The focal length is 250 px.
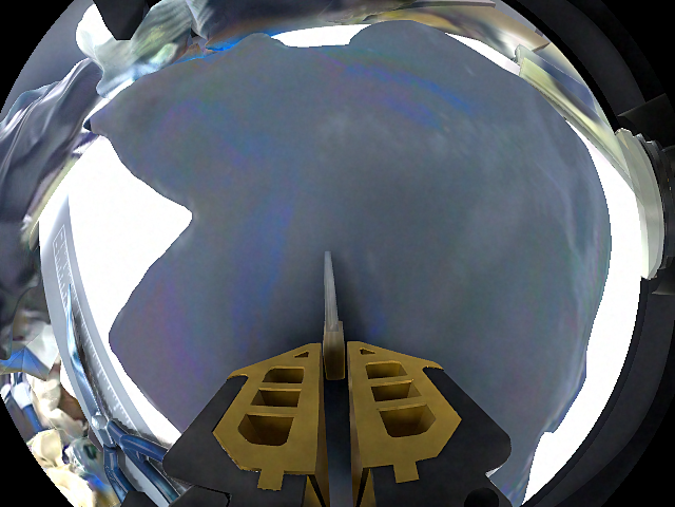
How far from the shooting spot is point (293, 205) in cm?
12.1

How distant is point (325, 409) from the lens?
3.61 inches

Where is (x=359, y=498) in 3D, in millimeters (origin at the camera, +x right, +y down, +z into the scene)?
(5, 57, 39)

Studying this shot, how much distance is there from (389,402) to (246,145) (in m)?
0.15

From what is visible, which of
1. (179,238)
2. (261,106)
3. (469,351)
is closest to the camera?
(469,351)

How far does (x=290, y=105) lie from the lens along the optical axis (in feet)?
0.46

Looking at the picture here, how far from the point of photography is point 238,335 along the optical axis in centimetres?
10.3

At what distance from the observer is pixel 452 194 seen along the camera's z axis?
11.7 centimetres

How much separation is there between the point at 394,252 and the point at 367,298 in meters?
0.02

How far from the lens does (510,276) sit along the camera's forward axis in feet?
0.35

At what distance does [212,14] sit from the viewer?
168 millimetres

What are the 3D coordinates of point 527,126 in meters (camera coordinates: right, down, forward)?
(0.143, -0.096, 0.134)

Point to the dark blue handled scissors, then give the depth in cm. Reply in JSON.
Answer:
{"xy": [134, 443], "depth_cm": 7.7}

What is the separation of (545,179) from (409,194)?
103mm

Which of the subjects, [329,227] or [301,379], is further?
[329,227]

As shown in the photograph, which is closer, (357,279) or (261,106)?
(357,279)

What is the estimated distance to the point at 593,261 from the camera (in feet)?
0.34

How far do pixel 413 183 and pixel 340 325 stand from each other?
77 mm
